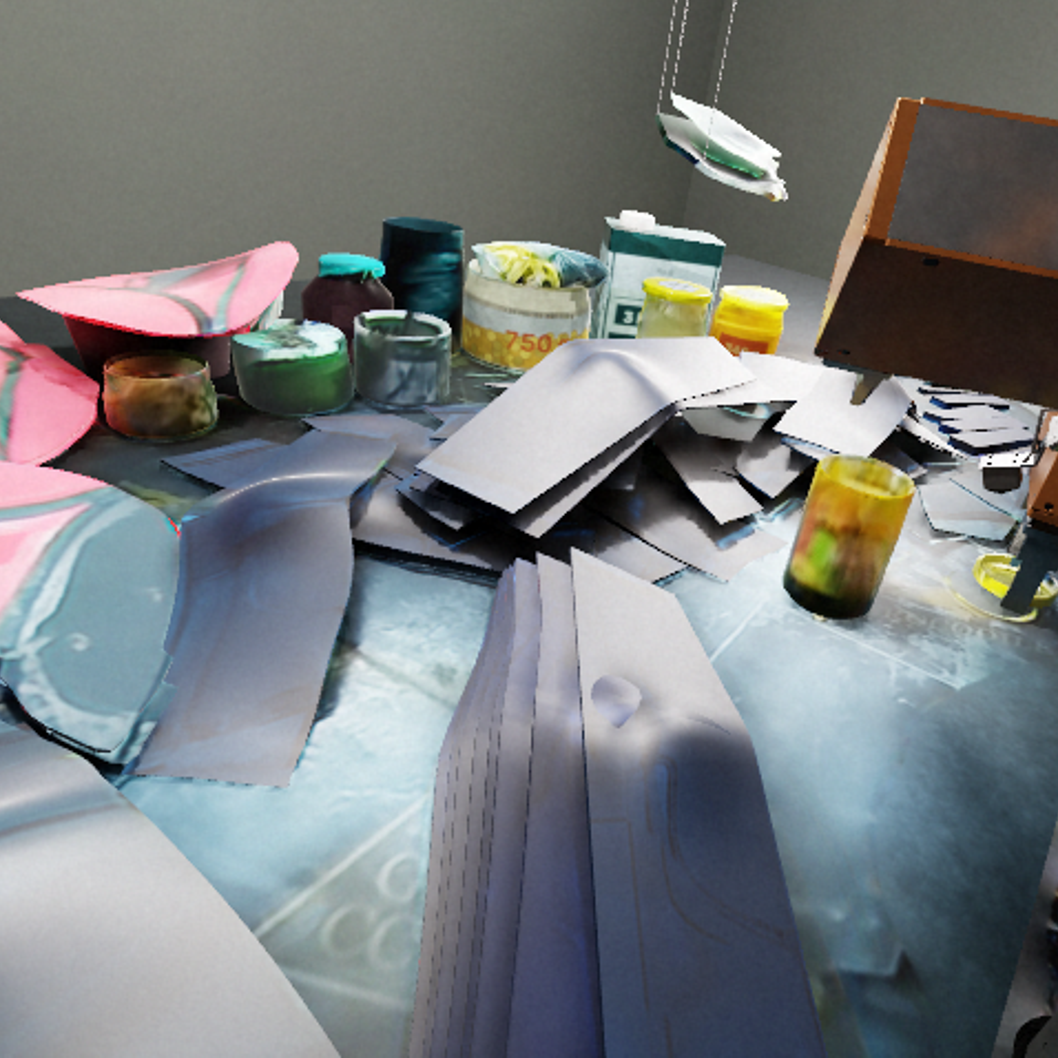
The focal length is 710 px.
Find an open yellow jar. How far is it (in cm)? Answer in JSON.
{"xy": [844, 494], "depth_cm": 41.8}
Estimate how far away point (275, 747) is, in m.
0.305
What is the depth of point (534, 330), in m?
0.751
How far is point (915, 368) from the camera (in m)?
0.254
